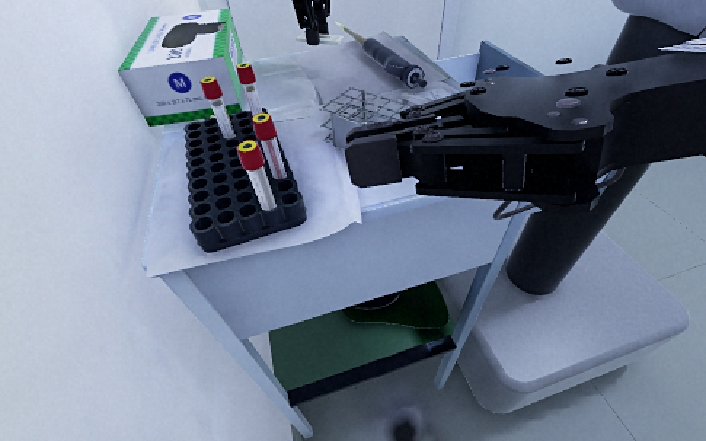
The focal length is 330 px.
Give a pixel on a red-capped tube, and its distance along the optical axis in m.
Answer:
(251,147), 0.232 m

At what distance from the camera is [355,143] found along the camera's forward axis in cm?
12.1

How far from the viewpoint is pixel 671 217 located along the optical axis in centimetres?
127.3

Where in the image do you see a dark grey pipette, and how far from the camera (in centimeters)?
[412,80], 44.9 centimeters

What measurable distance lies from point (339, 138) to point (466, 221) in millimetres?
170

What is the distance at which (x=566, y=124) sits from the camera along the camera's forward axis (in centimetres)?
8.5

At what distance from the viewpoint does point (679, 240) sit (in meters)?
1.20

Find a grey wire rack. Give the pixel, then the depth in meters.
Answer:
(345, 125), 0.339 meters

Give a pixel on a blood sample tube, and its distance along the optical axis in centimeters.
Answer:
(216, 104), 32.4 centimeters

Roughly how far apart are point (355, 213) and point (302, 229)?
1.96 inches

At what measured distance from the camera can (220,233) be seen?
274mm

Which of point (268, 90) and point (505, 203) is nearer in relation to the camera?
point (505, 203)

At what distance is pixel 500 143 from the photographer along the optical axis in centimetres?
9.4

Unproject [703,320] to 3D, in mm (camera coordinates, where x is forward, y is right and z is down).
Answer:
(993, 1085, 310)

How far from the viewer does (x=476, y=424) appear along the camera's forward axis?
0.85 meters

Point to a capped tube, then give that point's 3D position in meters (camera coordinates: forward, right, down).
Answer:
(265,198), at (0.265, -0.070, -0.018)

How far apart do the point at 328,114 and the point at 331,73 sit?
0.12 m

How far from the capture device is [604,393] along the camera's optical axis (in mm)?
878

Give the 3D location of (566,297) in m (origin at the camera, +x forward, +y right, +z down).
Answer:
(0.798, 0.527, 0.189)

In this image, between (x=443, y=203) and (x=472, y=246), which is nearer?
(x=443, y=203)

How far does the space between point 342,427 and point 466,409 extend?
334 millimetres

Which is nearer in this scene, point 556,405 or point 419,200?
point 419,200
